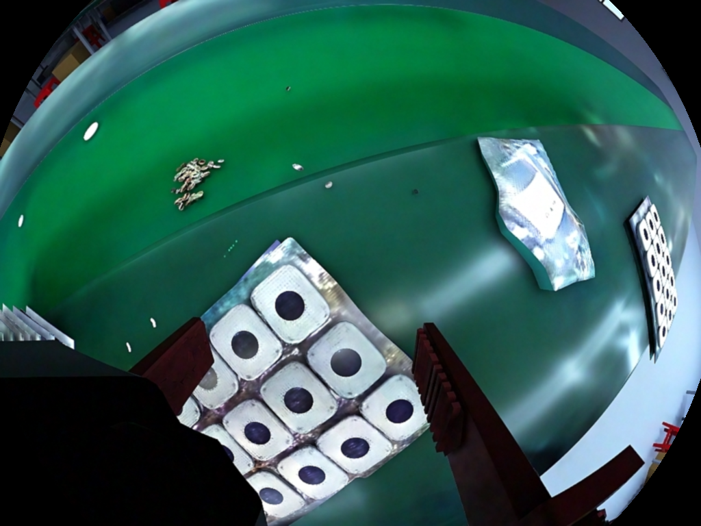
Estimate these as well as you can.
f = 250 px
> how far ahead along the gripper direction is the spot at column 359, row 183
That'd be 10.9 cm.
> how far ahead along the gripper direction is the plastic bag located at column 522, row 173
That'd be 11.6 cm.
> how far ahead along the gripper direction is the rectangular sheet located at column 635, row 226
That'd be 11.5 cm.
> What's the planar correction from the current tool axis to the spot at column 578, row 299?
Move the gripper 24.1 cm to the right and 2.4 cm down.
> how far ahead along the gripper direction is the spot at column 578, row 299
That'd be 8.0 cm.
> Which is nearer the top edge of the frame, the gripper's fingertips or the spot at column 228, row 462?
The gripper's fingertips are nearer the top of the frame than the spot at column 228, row 462.
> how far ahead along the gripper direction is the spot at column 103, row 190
That'd be 10.5 cm.
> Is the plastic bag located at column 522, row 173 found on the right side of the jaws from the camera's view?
Yes
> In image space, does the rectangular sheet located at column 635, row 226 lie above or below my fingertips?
The rectangular sheet located at column 635, row 226 appears above the fingertips in the picture.
